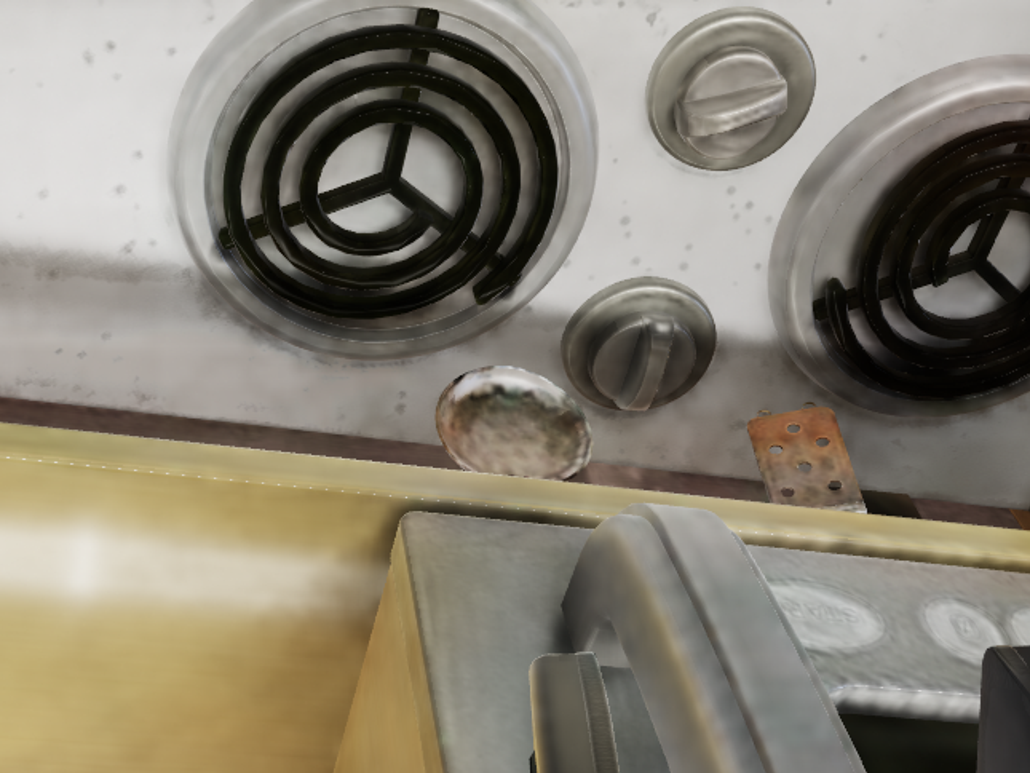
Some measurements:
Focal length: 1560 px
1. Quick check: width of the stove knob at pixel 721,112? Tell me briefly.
The span of the stove knob at pixel 721,112 from edge to edge is 3.5 centimeters.
